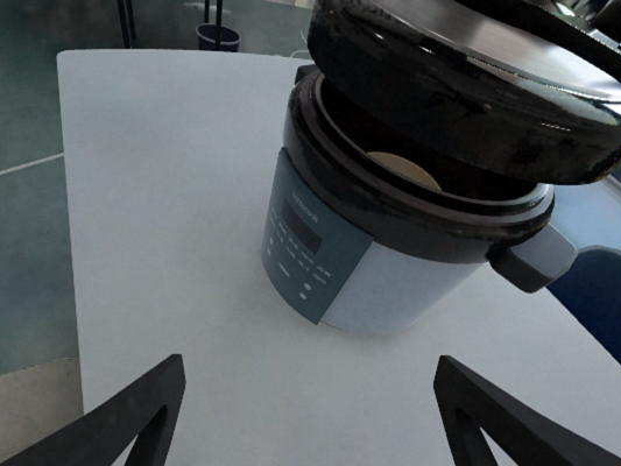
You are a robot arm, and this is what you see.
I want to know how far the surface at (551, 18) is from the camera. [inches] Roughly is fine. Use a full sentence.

The estimated depth of the surface at (551, 18) from the camera is 7 inches.

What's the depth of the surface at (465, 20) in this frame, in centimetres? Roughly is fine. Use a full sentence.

In this image, the depth of the surface at (465, 20) is roughly 19 centimetres.

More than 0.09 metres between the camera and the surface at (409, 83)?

Yep.

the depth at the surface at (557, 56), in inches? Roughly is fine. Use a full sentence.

Measured from the camera, the surface at (557, 56) is 7 inches away.

